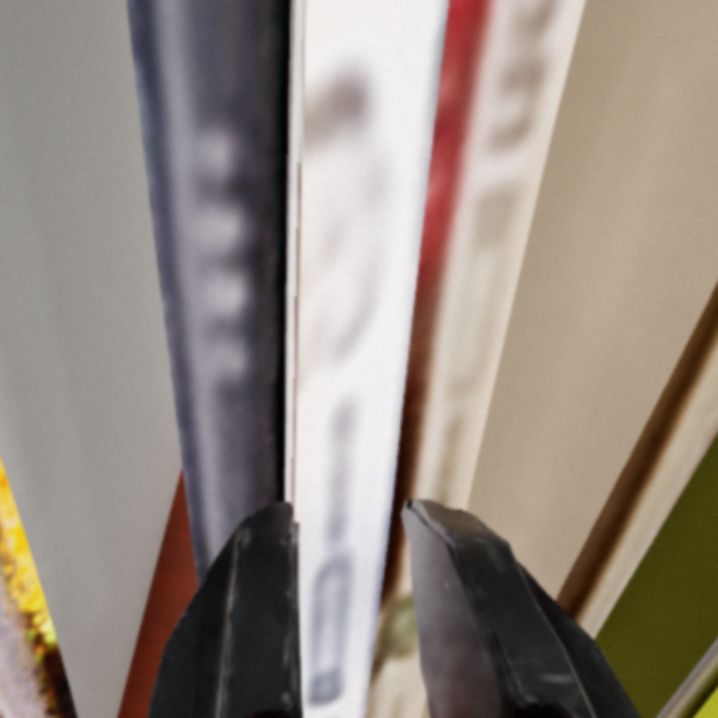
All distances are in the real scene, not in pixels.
line length pixel (640,189) to pixel (316,502)	6.9 cm
3D dist pixel (648,54) to pixel (77,450)	13.4 cm
camera range to pixel (648,54)	10.1 cm
sensor-to-pixel (609,445) distance	10.4 cm
estimated depth of pixel (316,502)	8.9 cm
pixel (241,422) distance to camera	10.3 cm
pixel (673,61) distance from viewpoint	9.7 cm
